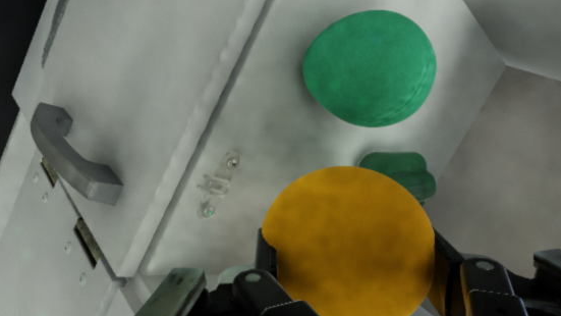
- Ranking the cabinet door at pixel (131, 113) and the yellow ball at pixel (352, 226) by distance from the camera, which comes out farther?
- The cabinet door
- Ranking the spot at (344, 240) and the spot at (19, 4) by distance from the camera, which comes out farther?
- The spot at (19, 4)
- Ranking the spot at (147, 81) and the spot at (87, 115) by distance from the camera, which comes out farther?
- The spot at (87, 115)
